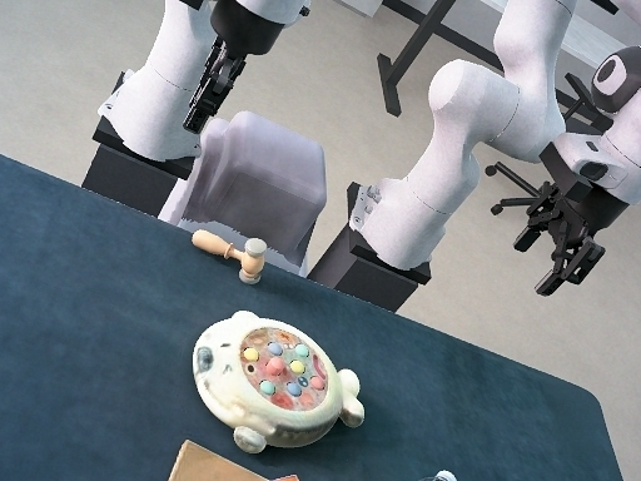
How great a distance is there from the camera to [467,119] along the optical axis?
3.986 ft

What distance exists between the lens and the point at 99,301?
1001mm

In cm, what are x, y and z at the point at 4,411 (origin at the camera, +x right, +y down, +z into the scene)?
(-35.1, 19.0, 82.4)

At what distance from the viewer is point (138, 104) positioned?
121.1 centimetres

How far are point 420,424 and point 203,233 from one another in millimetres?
451

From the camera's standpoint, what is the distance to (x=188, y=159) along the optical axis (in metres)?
1.29

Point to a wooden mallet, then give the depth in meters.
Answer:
(205,241), 1.158 meters

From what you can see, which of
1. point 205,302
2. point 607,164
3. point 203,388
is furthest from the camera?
point 205,302

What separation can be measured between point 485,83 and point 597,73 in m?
0.26

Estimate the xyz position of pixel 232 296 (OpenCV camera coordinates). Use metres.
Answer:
(-0.136, 0.086, 1.141)

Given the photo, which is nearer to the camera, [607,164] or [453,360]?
[607,164]

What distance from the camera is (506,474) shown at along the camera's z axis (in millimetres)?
1182

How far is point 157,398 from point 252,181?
1.786ft

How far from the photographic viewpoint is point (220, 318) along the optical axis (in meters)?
1.09

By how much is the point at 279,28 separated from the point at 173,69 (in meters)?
0.41

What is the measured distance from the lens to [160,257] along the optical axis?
1.12 metres

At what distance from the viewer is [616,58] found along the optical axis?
93.5cm

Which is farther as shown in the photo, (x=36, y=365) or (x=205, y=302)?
(x=205, y=302)
